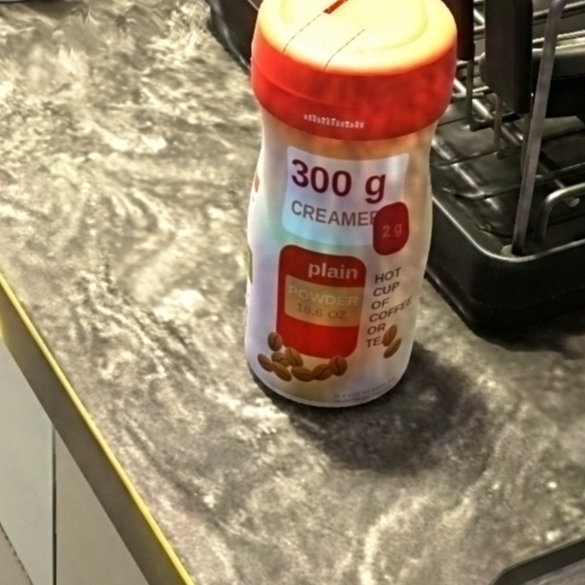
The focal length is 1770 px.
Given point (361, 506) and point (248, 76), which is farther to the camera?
point (248, 76)

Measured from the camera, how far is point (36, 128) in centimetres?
88.1

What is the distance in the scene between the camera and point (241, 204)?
843 mm

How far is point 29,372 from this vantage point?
30.96 inches

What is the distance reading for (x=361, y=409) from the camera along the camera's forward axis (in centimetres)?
74.0

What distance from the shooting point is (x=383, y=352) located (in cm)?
72.2

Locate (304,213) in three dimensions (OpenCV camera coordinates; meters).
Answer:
(0.005, -0.030, 0.675)

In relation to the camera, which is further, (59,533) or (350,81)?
(59,533)

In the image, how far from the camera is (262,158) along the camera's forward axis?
27.03 inches

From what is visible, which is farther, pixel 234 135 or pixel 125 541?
pixel 234 135

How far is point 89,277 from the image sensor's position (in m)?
0.80

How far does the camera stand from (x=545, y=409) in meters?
0.75

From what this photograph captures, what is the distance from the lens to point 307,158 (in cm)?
65.9

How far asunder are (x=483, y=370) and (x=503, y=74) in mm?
128

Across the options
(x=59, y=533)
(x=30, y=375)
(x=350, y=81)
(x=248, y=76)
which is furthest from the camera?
(x=248, y=76)

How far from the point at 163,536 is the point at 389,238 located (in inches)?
5.65

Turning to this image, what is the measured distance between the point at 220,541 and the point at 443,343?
15.2 cm

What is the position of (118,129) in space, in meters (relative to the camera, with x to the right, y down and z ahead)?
(-0.087, -0.081, 0.884)

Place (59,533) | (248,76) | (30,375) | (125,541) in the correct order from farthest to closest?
1. (248,76)
2. (59,533)
3. (30,375)
4. (125,541)

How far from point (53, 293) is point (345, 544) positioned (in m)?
0.19

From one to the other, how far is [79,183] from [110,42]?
0.417 feet

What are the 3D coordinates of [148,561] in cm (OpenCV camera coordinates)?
(-5.7, 10.6, 69.9)

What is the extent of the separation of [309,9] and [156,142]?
0.24 meters
